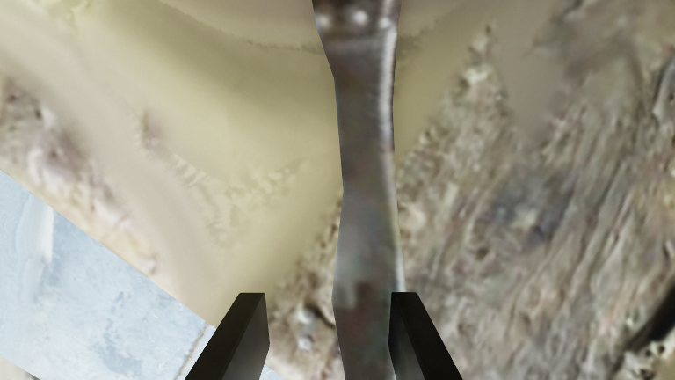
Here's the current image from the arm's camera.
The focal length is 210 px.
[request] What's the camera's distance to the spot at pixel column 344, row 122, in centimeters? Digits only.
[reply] 7.1
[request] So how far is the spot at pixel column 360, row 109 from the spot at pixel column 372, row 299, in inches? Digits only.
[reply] 2.6
